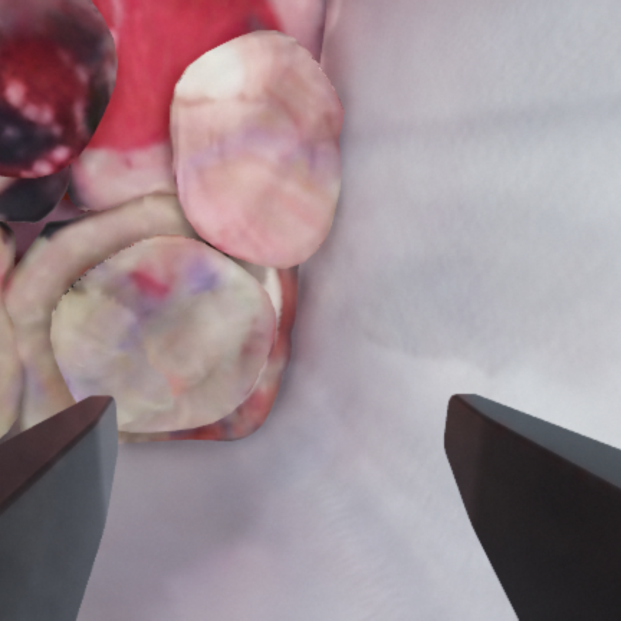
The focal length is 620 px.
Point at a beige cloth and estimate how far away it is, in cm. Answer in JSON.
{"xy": [170, 374], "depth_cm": 33.5}
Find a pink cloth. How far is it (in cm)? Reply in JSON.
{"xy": [249, 127], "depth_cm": 32.2}
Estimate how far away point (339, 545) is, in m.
0.272
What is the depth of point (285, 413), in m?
0.376
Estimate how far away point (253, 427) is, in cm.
37.4
